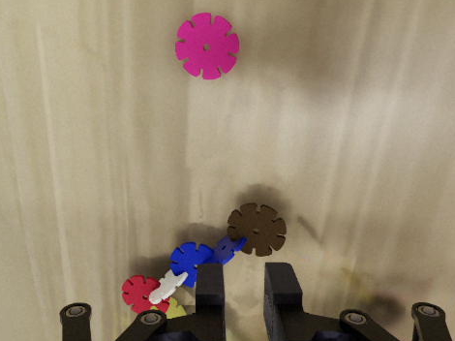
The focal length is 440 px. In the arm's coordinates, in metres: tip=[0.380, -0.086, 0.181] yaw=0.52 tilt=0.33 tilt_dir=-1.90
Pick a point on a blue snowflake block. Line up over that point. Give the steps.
Blue snowflake block: at (181, 259)
Going straight down, the gripper lands at: (281, 149)
Gap right in the image ≈ -0.052 m
Gap up in the image ≈ -0.069 m
Image right, in the arm's axes = (cos(yaw), sin(yaw)) = (cos(0.52), sin(0.52)) = (0.868, 0.497)
Image up, in the arm's axes = (-sin(yaw), cos(yaw)) = (-0.497, 0.868)
Move = gap right × image right + gap up × image up = -0.052 × (0.868, 0.497) + (-0.069) × (-0.497, 0.868) = (-0.011, -0.086) m
Target = tip + move = (0.380, -0.086) + (-0.011, -0.086) = (0.369, -0.172) m
Length of the move = √((-0.011)² + (-0.086)²) = 0.087 m
Lined up already (within 0.02 m)? 0.087 ≥ 0.02, so no
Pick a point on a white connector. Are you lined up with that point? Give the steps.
White connector: at (166, 283)
Going straight down, the gripper lands at: (281, 149)
Gap right in the image ≈ -0.063 m
Gap up in the image ≈ -0.090 m
Image right, in the arm's axes = (cos(yaw), sin(yaw)) = (cos(0.52), sin(0.52)) = (0.868, 0.497)
Image up, in the arm's axes = (-sin(yaw), cos(yaw)) = (-0.497, 0.868)
Move = gap right × image right + gap up × image up = -0.063 × (0.868, 0.497) + (-0.090) × (-0.497, 0.868) = (-0.010, -0.109) m
Target = tip + move = (0.380, -0.086) + (-0.010, -0.109) = (0.370, -0.195) m
Length of the move = √((-0.010)² + (-0.109)²) = 0.109 m
Lined up (within 0.02 m)? 0.109 ≥ 0.02, so no
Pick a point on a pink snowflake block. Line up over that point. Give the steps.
Pink snowflake block: at (203, 19)
Going straight down, the gripper lands at: (281, 149)
Gap right in the image ≈ -0.042 m
Gap up in the image ≈ 0.064 m
Image right, in the arm's axes = (cos(yaw), sin(yaw)) = (cos(0.52), sin(0.52)) = (0.868, 0.497)
Image up, in the arm's axes = (-sin(yaw), cos(yaw)) = (-0.497, 0.868)
Move = gap right × image right + gap up × image up = -0.042 × (0.868, 0.497) + 0.064 × (-0.497, 0.868) = (-0.068, 0.035) m
Target = tip + move = (0.380, -0.086) + (-0.068, 0.035) = (0.312, -0.051) m
Length of the move = √((-0.068)² + 0.035²) = 0.076 m
Lined up already (within 0.02 m)? 0.076 ≥ 0.02, so no
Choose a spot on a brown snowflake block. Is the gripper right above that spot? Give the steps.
Brown snowflake block: at (261, 244)
Going straight down, the gripper lands at: (281, 149)
Gap right in the image ≈ -0.006 m
Gap up in the image ≈ -0.050 m
Image right, in the arm's axes = (cos(yaw), sin(yaw)) = (cos(0.52), sin(0.52)) = (0.868, 0.497)
Image up, in the arm's axes = (-sin(yaw), cos(yaw)) = (-0.497, 0.868)
Move = gap right × image right + gap up × image up = -0.006 × (0.868, 0.497) + (-0.050) × (-0.497, 0.868) = (0.020, -0.046) m
Target = tip + move = (0.380, -0.086) + (0.020, -0.046) = (0.400, -0.132) m
Length of the move = √(0.020² + (-0.046)²) = 0.050 m
Lined up (within 0.02 m)? 0.050 ≥ 0.02, so no
